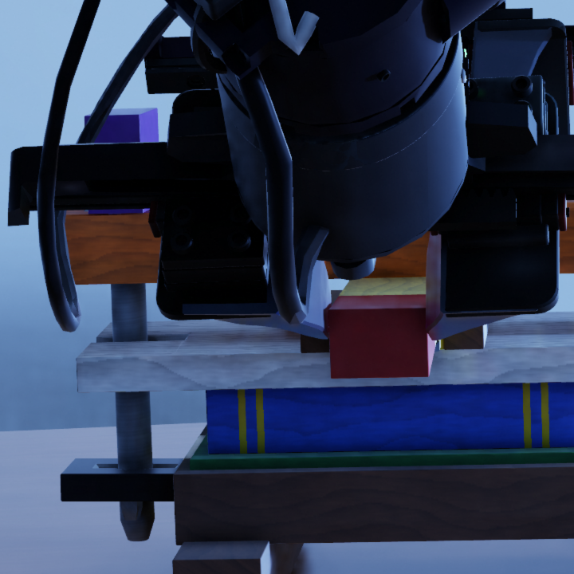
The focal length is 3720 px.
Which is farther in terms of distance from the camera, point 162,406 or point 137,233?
point 162,406

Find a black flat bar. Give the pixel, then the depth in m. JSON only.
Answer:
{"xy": [159, 480], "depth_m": 1.060}

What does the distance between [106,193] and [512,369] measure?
152mm

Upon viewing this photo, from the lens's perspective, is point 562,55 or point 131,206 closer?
point 131,206

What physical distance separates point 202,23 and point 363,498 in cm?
24.6

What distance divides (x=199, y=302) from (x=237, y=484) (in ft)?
0.37

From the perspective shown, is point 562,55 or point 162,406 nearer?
point 562,55

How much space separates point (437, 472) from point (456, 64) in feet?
0.63

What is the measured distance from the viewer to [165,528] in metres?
1.17

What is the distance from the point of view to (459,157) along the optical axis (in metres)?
0.89

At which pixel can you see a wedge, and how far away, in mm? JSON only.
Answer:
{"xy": [399, 340], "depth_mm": 979}

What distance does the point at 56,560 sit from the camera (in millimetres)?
1127

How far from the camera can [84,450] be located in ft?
4.34

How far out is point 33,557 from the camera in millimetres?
1132

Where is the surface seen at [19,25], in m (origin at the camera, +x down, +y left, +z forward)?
(-0.191, 0.195, 2.710)

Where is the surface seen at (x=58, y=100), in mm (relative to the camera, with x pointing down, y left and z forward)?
(-42, 52, 848)

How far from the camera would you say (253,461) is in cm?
103.0

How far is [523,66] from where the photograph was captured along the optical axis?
1.15 m

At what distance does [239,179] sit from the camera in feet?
2.94
